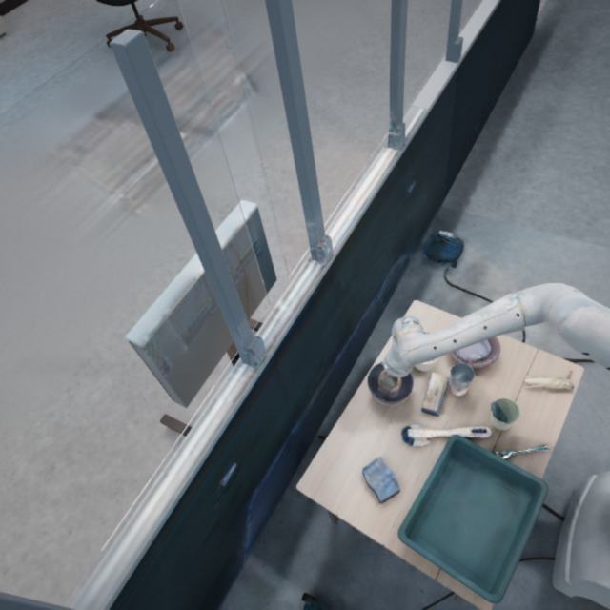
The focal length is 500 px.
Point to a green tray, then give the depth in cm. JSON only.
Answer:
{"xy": [488, 520], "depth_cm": 135.9}

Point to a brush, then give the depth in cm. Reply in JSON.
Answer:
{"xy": [418, 434], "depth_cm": 149.6}

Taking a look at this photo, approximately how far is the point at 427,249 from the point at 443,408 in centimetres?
112.8

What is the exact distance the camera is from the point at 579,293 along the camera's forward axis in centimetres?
114.0

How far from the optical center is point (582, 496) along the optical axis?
1628 mm

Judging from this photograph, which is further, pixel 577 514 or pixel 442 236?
pixel 442 236

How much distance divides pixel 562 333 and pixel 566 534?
34.91 inches

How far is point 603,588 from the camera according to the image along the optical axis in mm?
1392

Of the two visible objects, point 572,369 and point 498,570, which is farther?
point 572,369

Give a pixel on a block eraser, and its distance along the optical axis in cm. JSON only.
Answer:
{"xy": [434, 401], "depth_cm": 155.4}

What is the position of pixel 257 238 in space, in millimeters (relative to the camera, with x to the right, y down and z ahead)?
(-160, -225, 1707)

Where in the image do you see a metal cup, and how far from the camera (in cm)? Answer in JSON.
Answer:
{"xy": [458, 374], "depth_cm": 157.9}

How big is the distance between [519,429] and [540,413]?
0.088 metres

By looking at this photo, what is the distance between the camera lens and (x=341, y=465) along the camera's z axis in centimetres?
150.3

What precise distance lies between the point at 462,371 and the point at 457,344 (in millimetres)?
342

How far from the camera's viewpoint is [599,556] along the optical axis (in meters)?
1.427

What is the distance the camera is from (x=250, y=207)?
162.4 centimetres

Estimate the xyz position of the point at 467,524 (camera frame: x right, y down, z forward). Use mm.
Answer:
(440, 594, 1360)

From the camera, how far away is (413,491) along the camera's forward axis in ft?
4.703

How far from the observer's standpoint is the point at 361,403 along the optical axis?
5.297ft

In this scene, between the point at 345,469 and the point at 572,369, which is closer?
the point at 345,469
